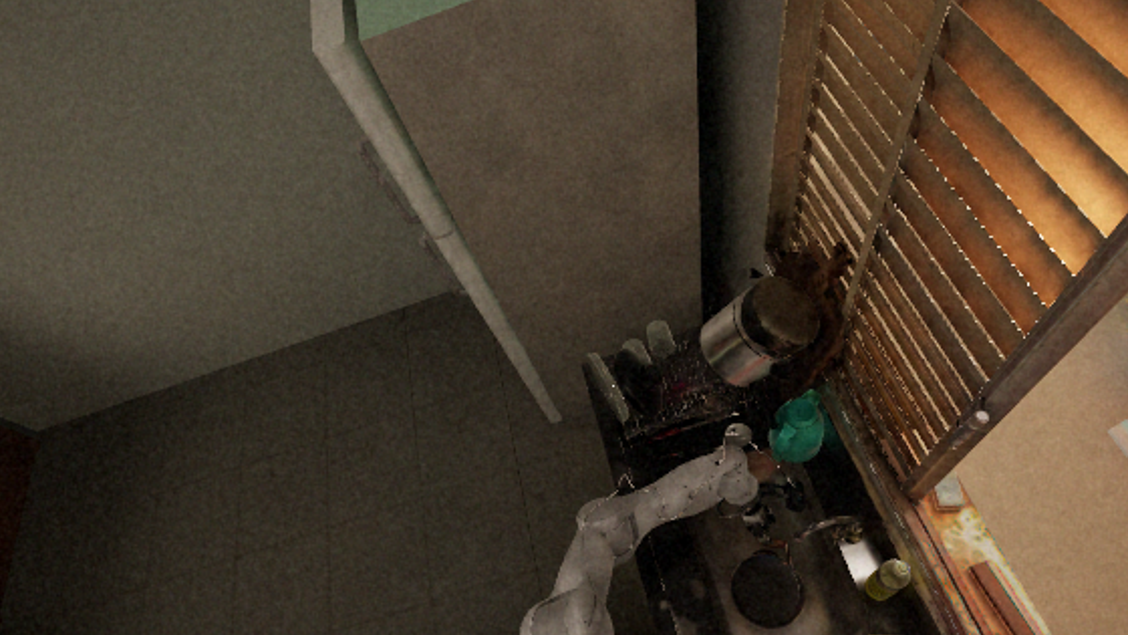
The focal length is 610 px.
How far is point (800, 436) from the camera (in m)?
1.353
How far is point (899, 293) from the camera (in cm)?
98.7
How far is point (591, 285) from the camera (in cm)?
179.3
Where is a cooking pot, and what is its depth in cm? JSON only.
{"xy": [772, 307], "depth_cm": 125.2}
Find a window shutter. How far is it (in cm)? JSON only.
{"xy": [1102, 156], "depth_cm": 54.4}
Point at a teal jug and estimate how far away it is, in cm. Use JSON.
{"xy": [784, 438], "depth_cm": 134.3}
